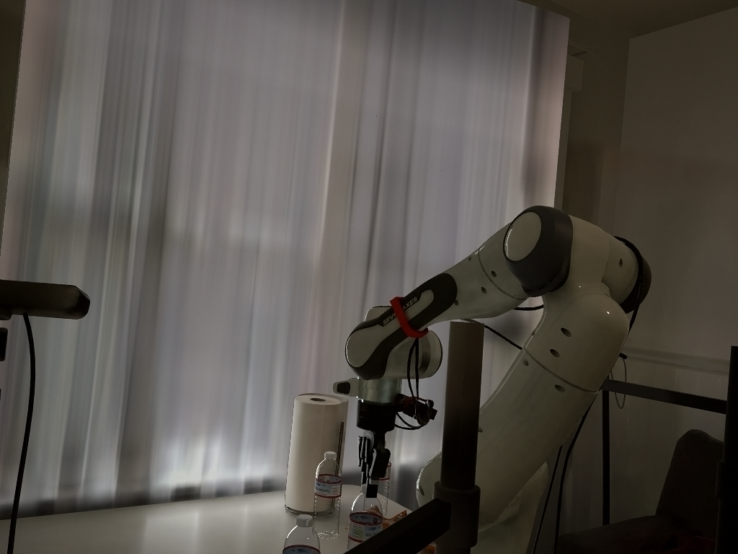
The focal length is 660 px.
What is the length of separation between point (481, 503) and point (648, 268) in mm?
389

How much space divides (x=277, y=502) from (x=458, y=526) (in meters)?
1.28

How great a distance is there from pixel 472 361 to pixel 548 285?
278mm

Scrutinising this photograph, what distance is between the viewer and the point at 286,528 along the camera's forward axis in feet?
5.18

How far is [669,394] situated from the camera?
52.38 inches

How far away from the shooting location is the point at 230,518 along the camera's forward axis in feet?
5.29

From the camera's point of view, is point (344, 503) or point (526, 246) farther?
point (344, 503)

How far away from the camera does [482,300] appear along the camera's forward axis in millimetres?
1010

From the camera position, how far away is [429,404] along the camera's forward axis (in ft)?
3.98

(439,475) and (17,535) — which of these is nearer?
(439,475)

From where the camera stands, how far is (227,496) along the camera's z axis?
1.77 m

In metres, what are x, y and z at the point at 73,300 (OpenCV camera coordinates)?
(-0.296, 0.023, 0.661)

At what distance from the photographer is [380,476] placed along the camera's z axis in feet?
3.98

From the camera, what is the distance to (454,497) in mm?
582

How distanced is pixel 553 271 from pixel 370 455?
58.4cm

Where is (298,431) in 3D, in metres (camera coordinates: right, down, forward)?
(-0.179, 0.393, 1.682)
